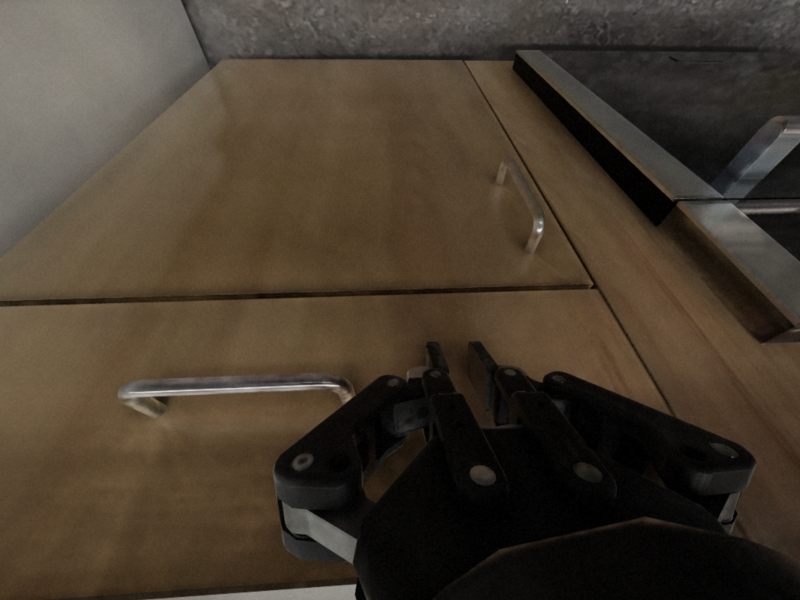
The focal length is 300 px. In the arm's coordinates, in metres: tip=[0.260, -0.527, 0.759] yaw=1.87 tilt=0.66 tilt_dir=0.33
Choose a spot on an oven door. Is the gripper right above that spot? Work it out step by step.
Oven door: pixel (786, 117)
Where the gripper would land: (400, 40)
Offset right in the picture ≈ 0.283 m
Offset up in the picture ≈ 0.065 m (measured parallel to the ground, though from here the point appears below the landing spot)
Picture right, in the arm's axes = (cos(yaw), sin(yaw)) = (cos(1.87), sin(1.87)) = (-0.295, 0.956)
Picture up, in the arm's axes = (-sin(yaw), cos(yaw)) = (-0.956, -0.295)
Move = offset right · picture right + offset up · picture up = 0.283 · (-0.295, 0.956) + 0.065 · (-0.956, -0.295) = (-0.146, 0.251) m
Goal = tip + move = (0.260, -0.527) + (-0.146, 0.251) = (0.114, -0.276) m
Distance to move = √((-0.146)² + 0.251²) = 0.290 m
Lined up (within 0.02 m)? 0.290 ≥ 0.02, so no
